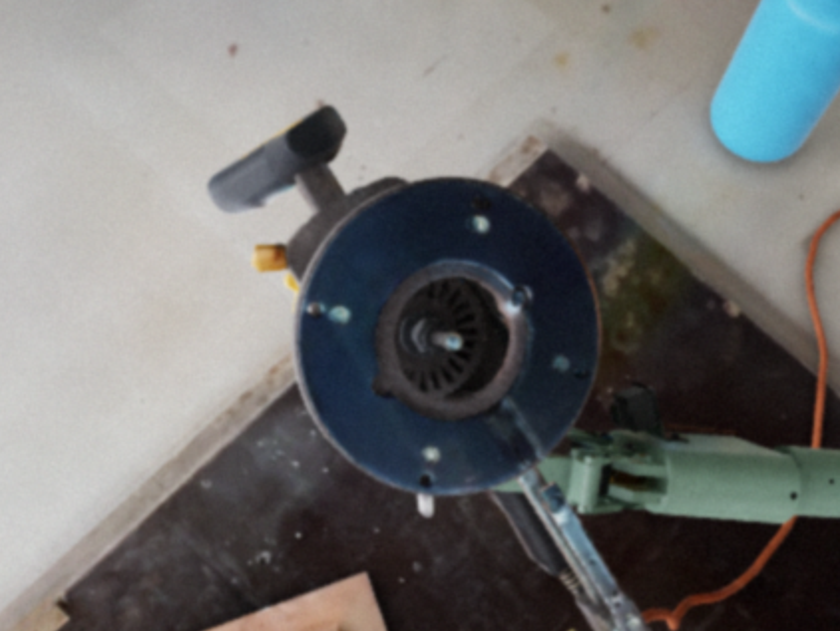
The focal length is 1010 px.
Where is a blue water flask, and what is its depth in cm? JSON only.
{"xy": [757, 94], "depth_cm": 102.6}
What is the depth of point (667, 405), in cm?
100.4
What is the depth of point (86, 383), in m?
1.00
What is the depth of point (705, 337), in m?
1.03
